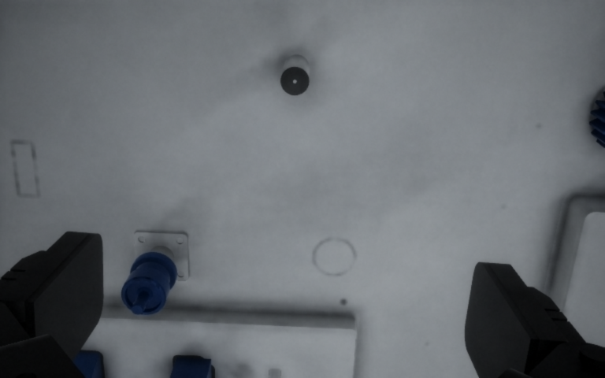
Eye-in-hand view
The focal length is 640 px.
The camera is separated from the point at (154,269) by 18.9 cm.
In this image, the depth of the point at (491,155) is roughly 19.7 cm.
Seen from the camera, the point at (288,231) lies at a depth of 20.8 cm.
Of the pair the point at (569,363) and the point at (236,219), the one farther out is the point at (236,219).
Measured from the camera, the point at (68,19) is 18.4 cm away.
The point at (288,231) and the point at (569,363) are 11.8 cm apart.
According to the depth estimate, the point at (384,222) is 20.6 cm from the camera.
